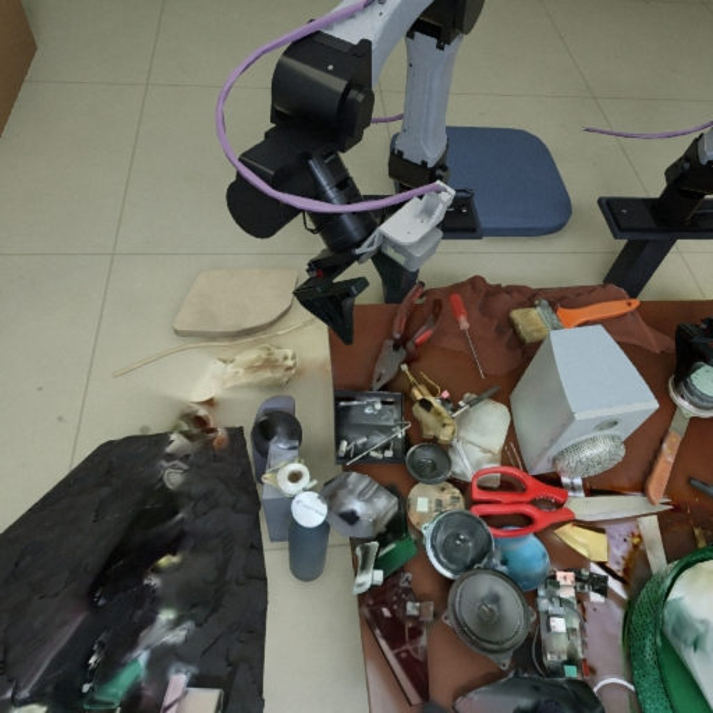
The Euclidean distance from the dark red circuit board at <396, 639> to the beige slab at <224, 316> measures 655 mm.
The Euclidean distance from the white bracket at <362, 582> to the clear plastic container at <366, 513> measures 77 mm.
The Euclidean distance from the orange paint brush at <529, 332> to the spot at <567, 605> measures 374 mm.
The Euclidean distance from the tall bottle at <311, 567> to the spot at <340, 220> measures 468 mm.
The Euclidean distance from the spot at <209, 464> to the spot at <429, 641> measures 419 mm.
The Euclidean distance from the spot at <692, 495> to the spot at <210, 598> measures 640 mm.
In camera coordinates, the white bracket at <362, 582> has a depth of 646 mm.
